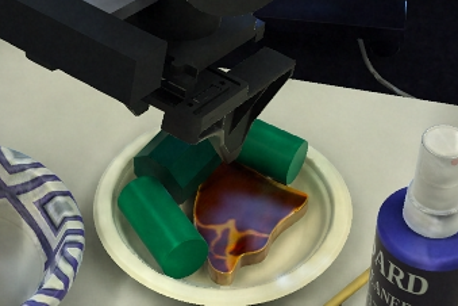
(1) The green cylinder at (162, 214): how wide, in m?
Solution: 0.029 m
(2) The green cylinder at (162, 214) length, in m?
Solution: 0.066 m
(3) what is distance between the green cylinder at (162, 214) and the toy steak at (229, 198)
In m, please.
Solution: 0.055 m
(4) Need depth of the green cylinder at (162, 214) from the camera. In m, please.
Solution: 0.762 m
(5) Could you estimate how far the toy steak is from the camera, in m?
Solution: 0.801 m
